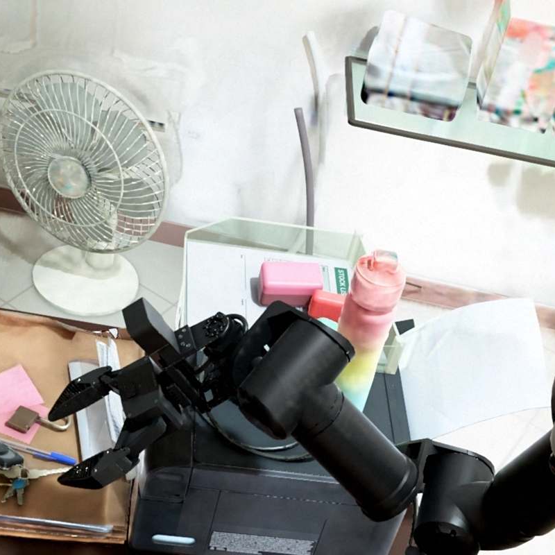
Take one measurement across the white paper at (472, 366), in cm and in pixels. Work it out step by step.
True size ≈ 19.5 cm
Opposite edges: (401, 383), (543, 351)
Apparent size = √((543 - 401)² + (383 - 351)²) = 146 px
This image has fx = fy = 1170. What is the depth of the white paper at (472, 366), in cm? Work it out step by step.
Distance = focal length · true size / apparent size = 1170 · 19.5 / 146 = 156.3 cm
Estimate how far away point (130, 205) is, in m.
2.798
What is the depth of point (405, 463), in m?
1.326
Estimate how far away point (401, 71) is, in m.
2.530
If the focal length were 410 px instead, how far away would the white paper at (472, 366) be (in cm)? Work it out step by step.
Distance = focal length · true size / apparent size = 410 · 19.5 / 146 = 54.8 cm
